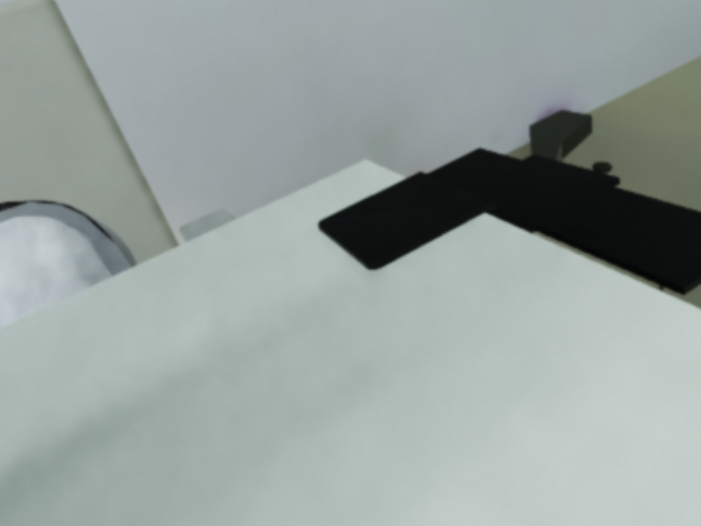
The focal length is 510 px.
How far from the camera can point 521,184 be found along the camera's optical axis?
22.4 cm

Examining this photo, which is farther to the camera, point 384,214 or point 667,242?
point 384,214

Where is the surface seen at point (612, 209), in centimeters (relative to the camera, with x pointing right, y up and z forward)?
(9.8, 2.1, 19.1)

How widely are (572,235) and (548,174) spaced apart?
51mm

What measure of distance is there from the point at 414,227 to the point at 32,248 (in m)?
0.207

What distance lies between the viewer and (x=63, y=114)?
2.277 ft

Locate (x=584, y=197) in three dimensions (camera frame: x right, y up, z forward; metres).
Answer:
(0.093, 0.026, 0.202)

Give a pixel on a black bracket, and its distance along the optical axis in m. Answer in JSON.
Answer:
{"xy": [576, 217], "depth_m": 0.193}

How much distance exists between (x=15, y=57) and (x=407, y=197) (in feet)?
2.223

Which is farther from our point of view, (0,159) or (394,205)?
(0,159)

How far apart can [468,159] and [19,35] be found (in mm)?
658

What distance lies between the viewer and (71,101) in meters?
0.692

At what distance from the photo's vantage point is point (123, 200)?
2.535 ft

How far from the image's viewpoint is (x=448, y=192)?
0.197 meters

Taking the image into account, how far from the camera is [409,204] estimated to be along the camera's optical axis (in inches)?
7.78

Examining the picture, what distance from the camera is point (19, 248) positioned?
10.45 inches

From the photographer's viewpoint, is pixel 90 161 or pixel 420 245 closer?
pixel 420 245

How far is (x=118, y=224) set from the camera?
0.782m
